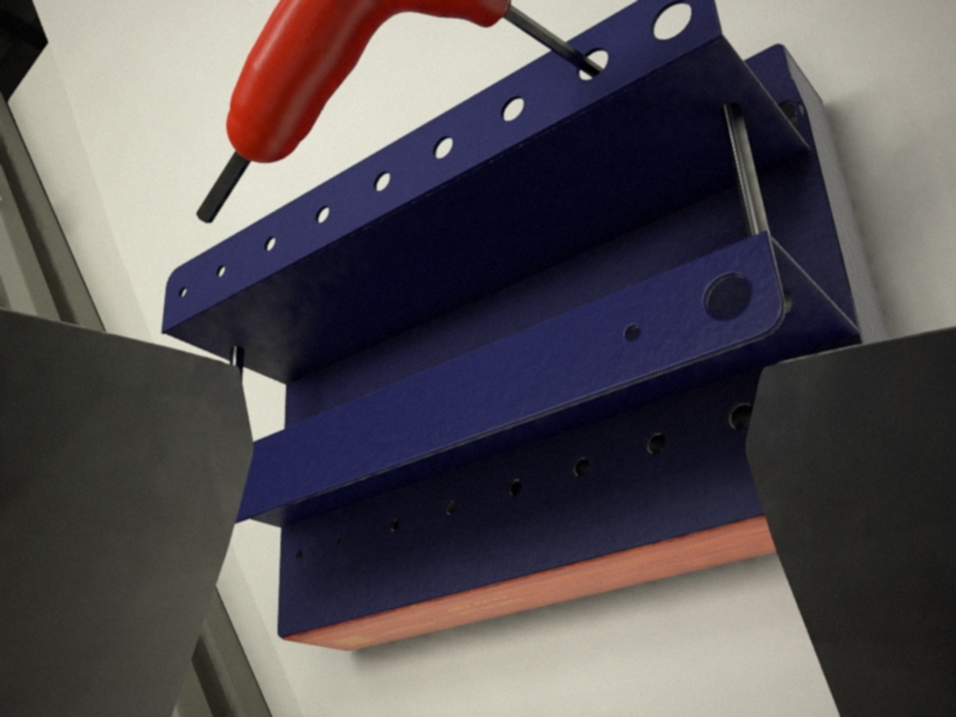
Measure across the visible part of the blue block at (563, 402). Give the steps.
True size ≈ 12.9 cm
Endpoints: (450, 109), (633, 584)
Apparent size = √((633 − 450)² + (584 − 109)²) = 509 px
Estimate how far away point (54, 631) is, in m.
0.06
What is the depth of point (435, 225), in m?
0.26
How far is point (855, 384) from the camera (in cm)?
7.8
